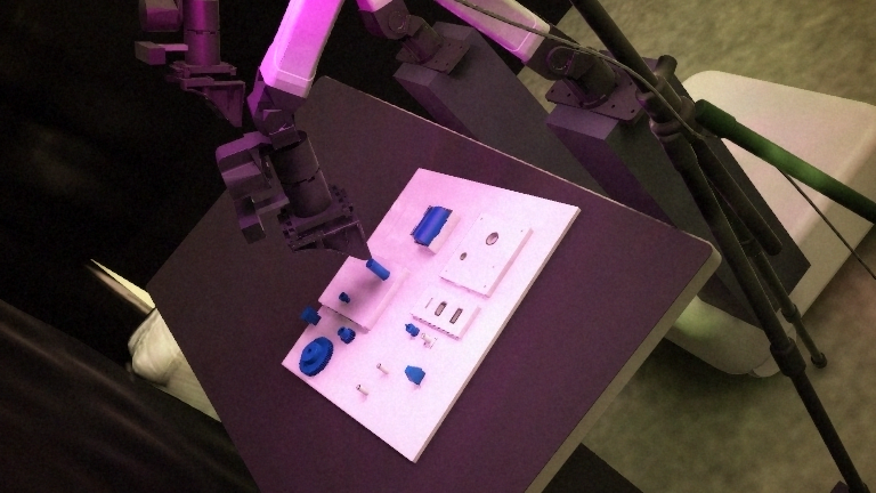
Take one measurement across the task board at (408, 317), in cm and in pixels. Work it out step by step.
Actual span ≈ 38.2 cm
Edge pixels: (346, 412), (494, 187)
Apparent span = sqrt((494 - 346)^2 + (412 - 187)^2) = 269 px
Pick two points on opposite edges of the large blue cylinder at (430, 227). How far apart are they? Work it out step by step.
Actual span ≈ 5.9 cm
Edge pixels: (421, 242), (443, 209)
Apparent span = sqrt((443 - 421)^2 + (242 - 209)^2) = 40 px
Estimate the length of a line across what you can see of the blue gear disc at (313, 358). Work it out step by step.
Actual span ≈ 6.4 cm
Edge pixels: (301, 371), (331, 341)
Apparent span = sqrt((331 - 301)^2 + (371 - 341)^2) = 42 px
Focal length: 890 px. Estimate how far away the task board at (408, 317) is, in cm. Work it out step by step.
Depth = focal length * actual span / apparent span = 890 * 38.2 / 269 = 126.4 cm
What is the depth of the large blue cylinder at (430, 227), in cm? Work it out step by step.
Depth = focal length * actual span / apparent span = 890 * 5.9 / 40 = 131.3 cm
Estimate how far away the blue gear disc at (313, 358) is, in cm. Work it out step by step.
Depth = focal length * actual span / apparent span = 890 * 6.4 / 42 = 135.6 cm
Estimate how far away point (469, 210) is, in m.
1.307
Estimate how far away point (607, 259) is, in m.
1.078
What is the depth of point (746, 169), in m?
1.729
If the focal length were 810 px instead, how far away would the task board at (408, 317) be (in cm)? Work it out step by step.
Depth = focal length * actual span / apparent span = 810 * 38.2 / 269 = 115.0 cm
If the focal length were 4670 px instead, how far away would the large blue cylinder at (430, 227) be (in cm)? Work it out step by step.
Depth = focal length * actual span / apparent span = 4670 * 5.9 / 40 = 688.8 cm
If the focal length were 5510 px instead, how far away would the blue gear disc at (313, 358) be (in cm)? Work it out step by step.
Depth = focal length * actual span / apparent span = 5510 * 6.4 / 42 = 839.6 cm
